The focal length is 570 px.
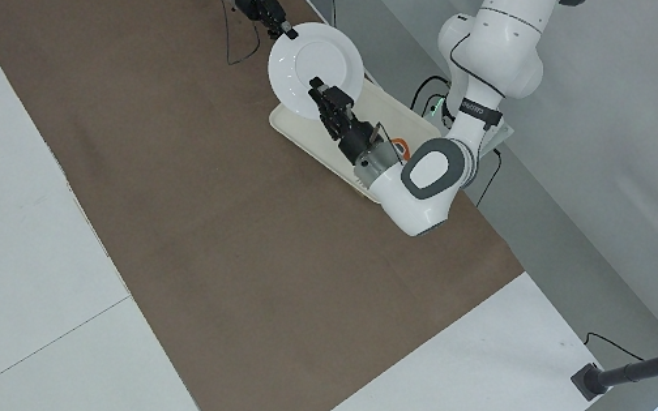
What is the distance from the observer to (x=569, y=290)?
6.920ft

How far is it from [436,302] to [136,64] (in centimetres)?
98.3

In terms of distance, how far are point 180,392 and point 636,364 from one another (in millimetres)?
917

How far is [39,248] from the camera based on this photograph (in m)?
1.311

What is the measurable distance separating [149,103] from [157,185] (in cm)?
23.5

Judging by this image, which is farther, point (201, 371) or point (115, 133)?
point (115, 133)

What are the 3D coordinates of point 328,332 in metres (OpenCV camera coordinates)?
(-0.001, 0.284, 1.259)

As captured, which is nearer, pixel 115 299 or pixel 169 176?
pixel 115 299

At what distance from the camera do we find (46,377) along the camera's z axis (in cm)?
119.7

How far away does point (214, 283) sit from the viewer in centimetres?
129.3

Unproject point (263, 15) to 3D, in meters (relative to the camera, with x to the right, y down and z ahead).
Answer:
(-0.148, -0.428, 1.310)

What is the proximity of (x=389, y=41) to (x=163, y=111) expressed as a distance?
1.363 meters

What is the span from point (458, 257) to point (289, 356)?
1.515 feet

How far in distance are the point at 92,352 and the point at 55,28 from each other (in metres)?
0.883

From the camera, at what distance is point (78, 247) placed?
131.6 cm

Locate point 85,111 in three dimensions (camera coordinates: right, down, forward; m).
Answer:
(-0.611, -0.234, 1.458)

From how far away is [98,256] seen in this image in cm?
130.9

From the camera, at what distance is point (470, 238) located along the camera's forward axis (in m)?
1.366

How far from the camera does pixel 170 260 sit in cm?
131.0

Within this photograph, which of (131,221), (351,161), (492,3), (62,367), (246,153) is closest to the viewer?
(492,3)

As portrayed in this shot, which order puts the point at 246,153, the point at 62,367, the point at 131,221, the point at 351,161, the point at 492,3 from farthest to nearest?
1. the point at 246,153
2. the point at 131,221
3. the point at 62,367
4. the point at 351,161
5. the point at 492,3

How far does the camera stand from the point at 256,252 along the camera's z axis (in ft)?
4.354

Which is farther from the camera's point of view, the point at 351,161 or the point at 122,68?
the point at 122,68
